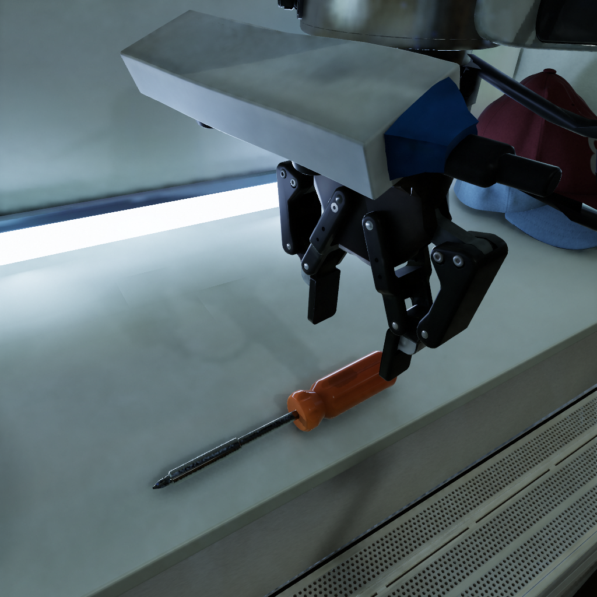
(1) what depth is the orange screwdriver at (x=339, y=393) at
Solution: Around 33.0 centimetres
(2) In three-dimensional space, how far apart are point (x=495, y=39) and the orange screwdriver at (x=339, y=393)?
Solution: Around 23.1 centimetres
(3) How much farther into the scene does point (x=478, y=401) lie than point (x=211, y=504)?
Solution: Around 14.7 centimetres
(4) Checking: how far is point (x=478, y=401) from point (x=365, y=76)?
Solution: Around 37.4 centimetres
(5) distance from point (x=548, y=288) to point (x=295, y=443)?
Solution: Around 34.5 centimetres
